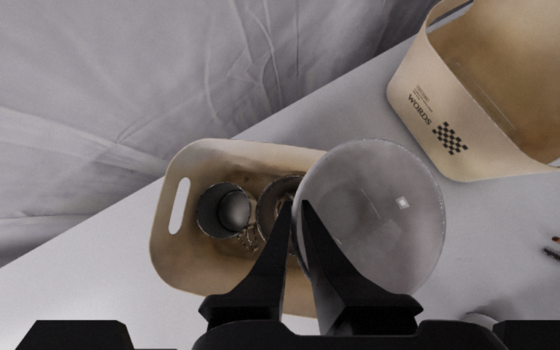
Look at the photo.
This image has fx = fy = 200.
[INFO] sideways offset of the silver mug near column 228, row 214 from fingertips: left by 10.4 centimetres
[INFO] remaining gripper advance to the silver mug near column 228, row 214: 13.7 centimetres
